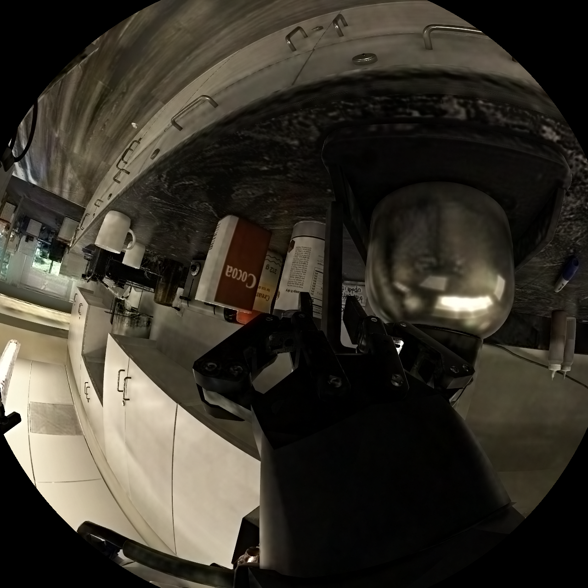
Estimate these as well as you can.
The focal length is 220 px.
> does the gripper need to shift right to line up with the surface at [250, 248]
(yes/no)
No
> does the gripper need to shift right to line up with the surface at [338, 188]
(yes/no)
Yes
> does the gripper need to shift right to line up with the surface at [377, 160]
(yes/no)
Yes
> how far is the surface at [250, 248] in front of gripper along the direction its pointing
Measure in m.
About 0.21 m
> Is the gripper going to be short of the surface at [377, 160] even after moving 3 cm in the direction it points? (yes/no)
No
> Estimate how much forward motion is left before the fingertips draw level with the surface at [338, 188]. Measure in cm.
About 4 cm
